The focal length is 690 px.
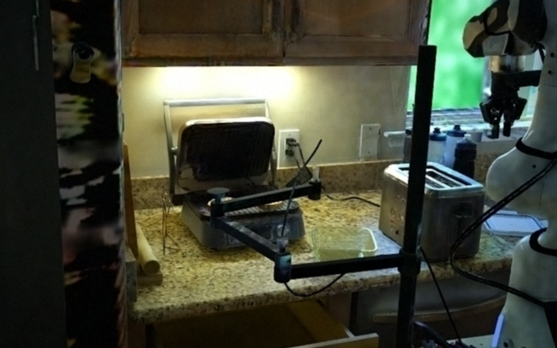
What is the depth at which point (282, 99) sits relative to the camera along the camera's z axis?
216.7 cm

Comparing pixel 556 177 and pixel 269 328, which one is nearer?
pixel 556 177

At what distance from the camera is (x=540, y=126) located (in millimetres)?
1226

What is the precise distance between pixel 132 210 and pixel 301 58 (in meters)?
0.616

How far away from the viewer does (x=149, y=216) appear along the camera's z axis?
79.73 inches

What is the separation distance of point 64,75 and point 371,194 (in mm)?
1365

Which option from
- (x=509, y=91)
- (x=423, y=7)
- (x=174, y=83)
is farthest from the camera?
(x=174, y=83)

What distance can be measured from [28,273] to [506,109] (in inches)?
49.13

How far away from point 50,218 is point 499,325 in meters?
0.866

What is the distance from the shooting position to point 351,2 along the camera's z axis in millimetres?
1819

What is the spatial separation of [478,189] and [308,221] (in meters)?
0.519

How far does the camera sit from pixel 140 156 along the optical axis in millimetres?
2048

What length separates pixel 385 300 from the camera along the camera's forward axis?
174.0 cm

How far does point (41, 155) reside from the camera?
1.163 metres

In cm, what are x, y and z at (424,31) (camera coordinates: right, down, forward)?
(40.6, -39.8, 191.7)

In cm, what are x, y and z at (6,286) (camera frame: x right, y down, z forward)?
(-47.5, 19.7, 119.8)

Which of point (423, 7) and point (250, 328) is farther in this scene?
point (423, 7)

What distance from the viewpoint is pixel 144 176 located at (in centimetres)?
206.7

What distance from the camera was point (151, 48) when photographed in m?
1.649

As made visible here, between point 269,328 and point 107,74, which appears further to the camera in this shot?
point 269,328

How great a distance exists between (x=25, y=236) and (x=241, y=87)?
3.418 feet

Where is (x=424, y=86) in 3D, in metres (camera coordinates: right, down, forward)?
(0.235, -0.141, 1.103)

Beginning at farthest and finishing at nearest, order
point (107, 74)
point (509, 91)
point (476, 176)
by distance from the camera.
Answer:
point (476, 176), point (509, 91), point (107, 74)
